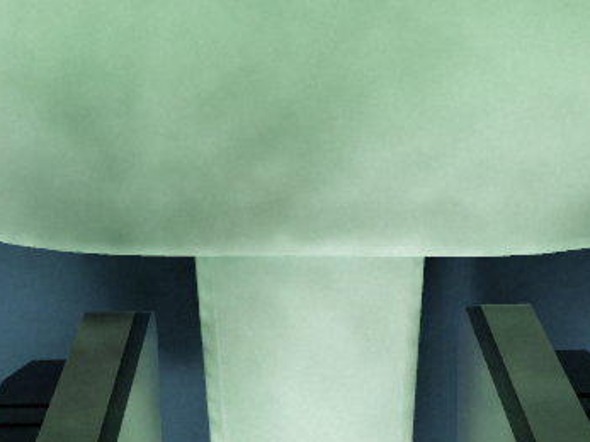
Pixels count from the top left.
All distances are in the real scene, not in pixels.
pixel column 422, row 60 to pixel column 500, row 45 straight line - 0.6 cm
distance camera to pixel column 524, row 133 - 12.8 cm
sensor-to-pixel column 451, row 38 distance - 12.2 cm
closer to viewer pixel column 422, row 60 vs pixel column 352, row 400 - Pixel column 422, row 60
